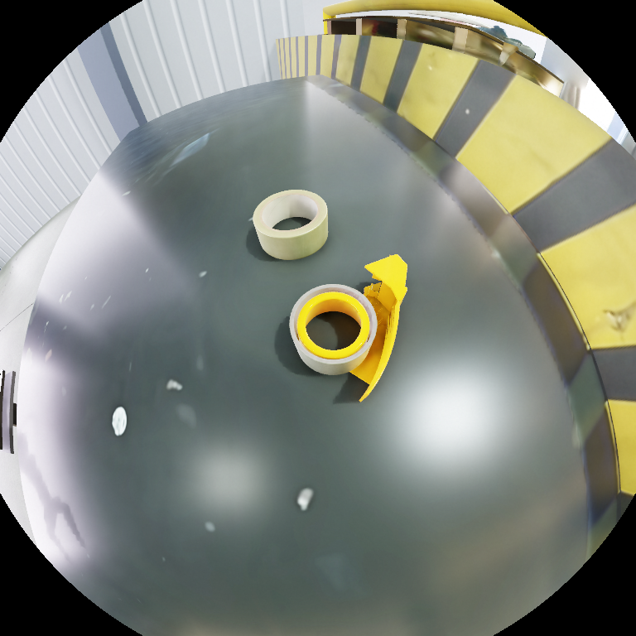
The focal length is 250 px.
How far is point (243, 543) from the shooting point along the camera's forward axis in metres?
0.185

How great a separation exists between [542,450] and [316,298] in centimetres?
35.5

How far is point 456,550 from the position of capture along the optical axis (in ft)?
0.535

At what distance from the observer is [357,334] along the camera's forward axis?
0.933 feet

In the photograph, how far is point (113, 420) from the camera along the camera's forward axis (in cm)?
24.5

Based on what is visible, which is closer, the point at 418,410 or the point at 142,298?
the point at 418,410

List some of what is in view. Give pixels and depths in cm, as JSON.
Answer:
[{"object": "yellow tape dispenser", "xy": [387, 268], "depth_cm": 25.2}, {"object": "grey tape roll", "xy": [319, 363], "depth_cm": 22.5}, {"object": "beige tape roll", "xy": [305, 207], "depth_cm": 34.8}]

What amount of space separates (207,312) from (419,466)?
31.4 cm

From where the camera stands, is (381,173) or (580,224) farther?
(381,173)

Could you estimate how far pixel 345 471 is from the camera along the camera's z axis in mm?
221

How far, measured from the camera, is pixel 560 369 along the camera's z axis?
0.240m

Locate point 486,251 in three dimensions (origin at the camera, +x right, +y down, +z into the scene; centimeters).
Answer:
(27.3, -10.8, 33.1)

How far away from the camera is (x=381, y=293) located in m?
0.282

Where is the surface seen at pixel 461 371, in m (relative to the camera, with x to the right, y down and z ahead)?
(0.169, 0.063, 0.257)

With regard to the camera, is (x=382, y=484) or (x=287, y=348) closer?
(x=382, y=484)

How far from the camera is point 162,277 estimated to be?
0.341 m

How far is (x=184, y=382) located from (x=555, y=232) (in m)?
0.624

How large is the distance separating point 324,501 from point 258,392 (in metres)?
0.138
